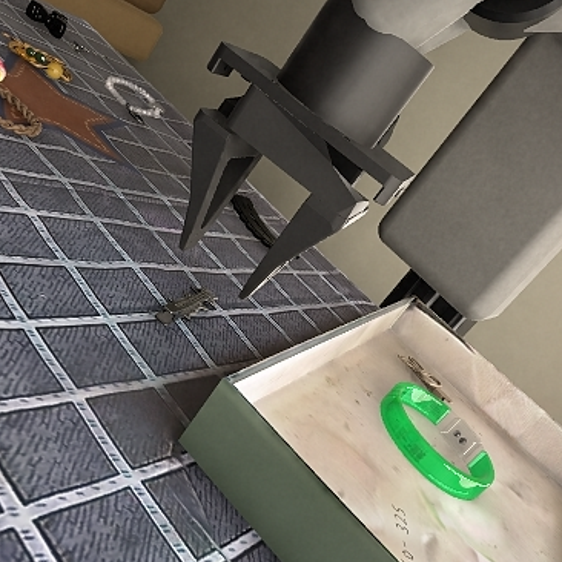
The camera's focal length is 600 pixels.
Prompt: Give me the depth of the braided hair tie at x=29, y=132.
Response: Roughly 38.5 cm.

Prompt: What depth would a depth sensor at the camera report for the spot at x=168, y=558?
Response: Roughly 20.0 cm.

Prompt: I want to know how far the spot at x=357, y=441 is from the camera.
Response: Roughly 32.1 cm.

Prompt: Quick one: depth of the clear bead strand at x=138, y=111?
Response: Roughly 56.4 cm.

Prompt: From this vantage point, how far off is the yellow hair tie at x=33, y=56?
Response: Roughly 48.7 cm.

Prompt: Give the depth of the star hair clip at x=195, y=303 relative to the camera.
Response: Roughly 33.5 cm.

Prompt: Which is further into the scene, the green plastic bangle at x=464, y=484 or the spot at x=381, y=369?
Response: The spot at x=381, y=369.

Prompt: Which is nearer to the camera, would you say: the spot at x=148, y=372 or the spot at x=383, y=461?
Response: The spot at x=148, y=372.

